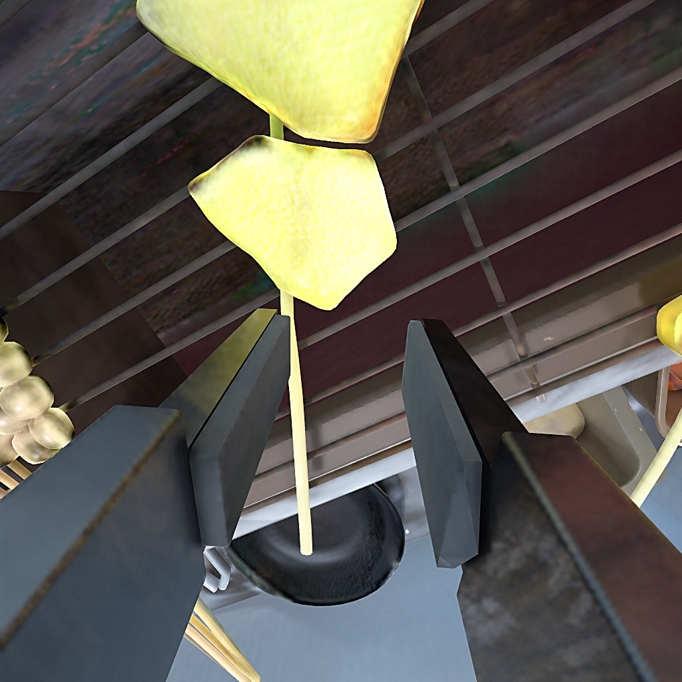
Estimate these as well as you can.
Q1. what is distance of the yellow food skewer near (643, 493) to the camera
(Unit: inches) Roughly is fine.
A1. 5 inches

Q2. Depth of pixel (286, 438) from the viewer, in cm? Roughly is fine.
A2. 16 centimeters

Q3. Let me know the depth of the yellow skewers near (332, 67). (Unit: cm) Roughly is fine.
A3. 9 centimeters

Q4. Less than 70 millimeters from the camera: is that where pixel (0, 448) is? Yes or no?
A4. No

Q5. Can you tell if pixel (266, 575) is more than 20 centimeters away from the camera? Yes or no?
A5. Yes

